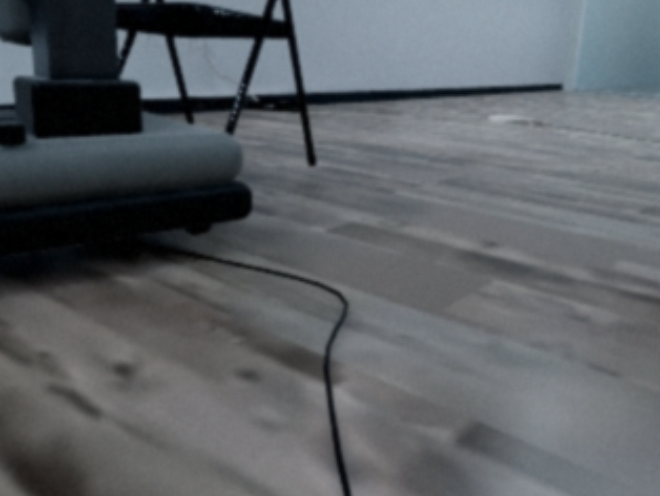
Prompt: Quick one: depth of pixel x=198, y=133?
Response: ~107.6 cm

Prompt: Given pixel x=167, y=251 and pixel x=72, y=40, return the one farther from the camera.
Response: pixel x=167, y=251

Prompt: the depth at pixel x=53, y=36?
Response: ~94.6 cm

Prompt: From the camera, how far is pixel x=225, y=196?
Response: ~108.5 cm

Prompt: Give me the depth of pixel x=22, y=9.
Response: ~103.1 cm

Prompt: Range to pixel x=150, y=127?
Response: ~113.2 cm

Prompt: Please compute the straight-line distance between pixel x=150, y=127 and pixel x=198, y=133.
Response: ~11.2 cm

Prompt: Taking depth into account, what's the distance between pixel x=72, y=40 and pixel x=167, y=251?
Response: ~37.3 cm

